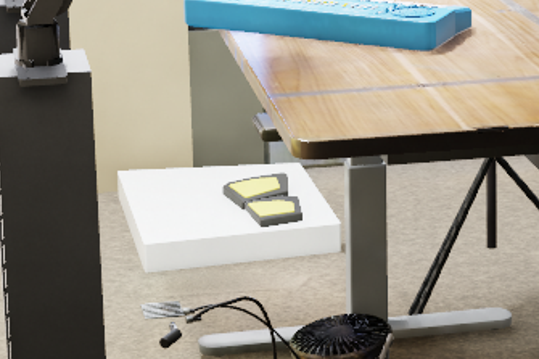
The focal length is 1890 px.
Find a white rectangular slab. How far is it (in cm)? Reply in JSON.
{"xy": [209, 232], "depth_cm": 446.0}
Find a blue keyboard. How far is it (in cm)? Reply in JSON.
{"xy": [271, 12], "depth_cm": 287.3}
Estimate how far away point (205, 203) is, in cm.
467.4
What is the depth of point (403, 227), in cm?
466.8
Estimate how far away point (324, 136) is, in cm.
234.0
